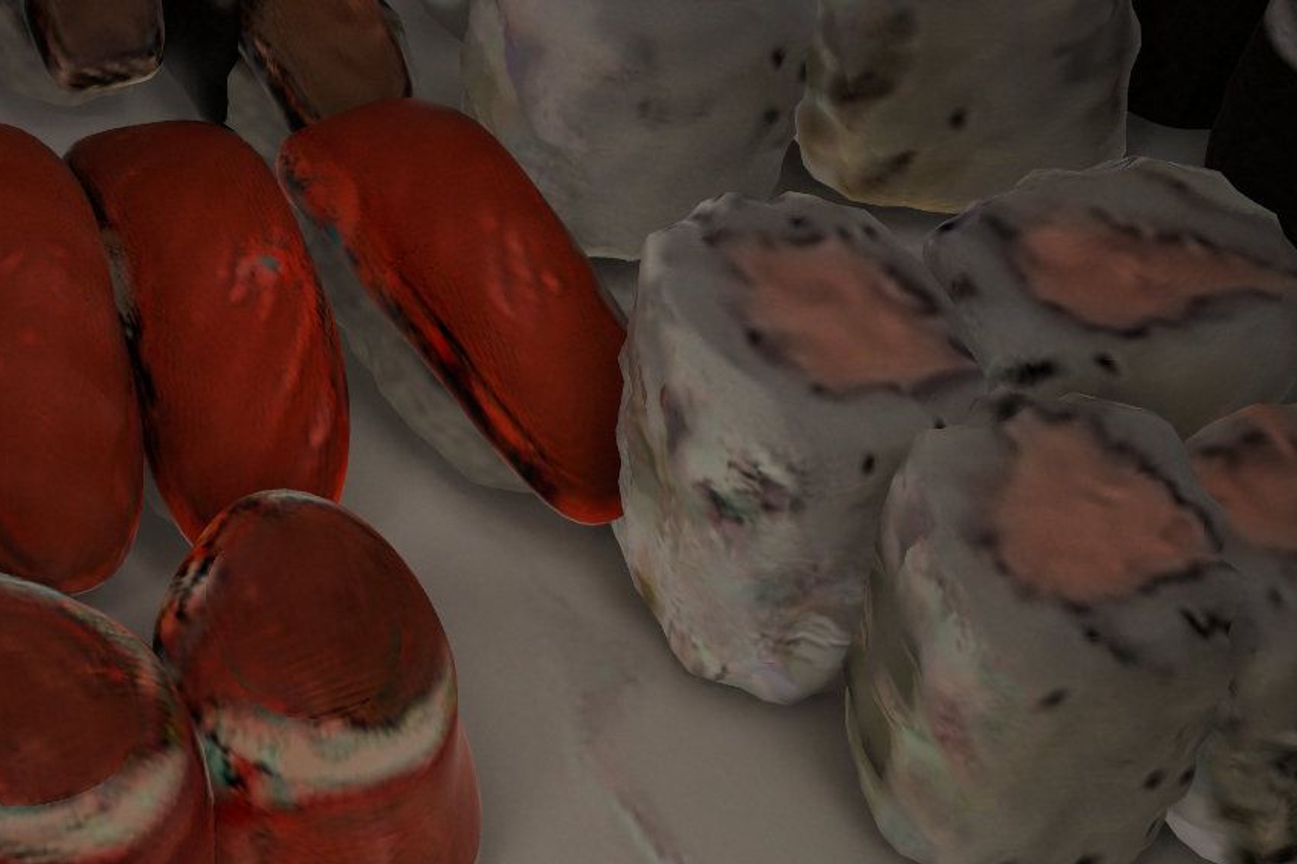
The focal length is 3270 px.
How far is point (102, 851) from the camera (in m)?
0.307
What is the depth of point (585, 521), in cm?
37.4
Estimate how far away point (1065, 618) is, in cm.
32.9
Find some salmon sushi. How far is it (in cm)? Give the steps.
Pixel: (276, 649)
Edges: (204, 751), (457, 681)
Span in pixels = sqrt((457 - 204)^2 + (751 - 681)^2) = 263 px
Real span: about 2.6 cm
Depth = focal length * real span / span in pixels = 3270 * 2.6 / 263 = 32.3 cm
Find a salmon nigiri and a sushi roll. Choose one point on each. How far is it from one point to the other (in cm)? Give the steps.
Salmon nigiri: at (414, 220), depth: about 37.6 cm
Sushi roll: at (1067, 589), depth: about 33.2 cm
Difference across the image: about 8.2 cm
Depth difference = 37.6 - 33.2 = 4.4 cm
Distance = sqrt(difference across the image^2 + depth difference^2) = sqrt(8.2^2 + 4.4^2) = 9.3 cm
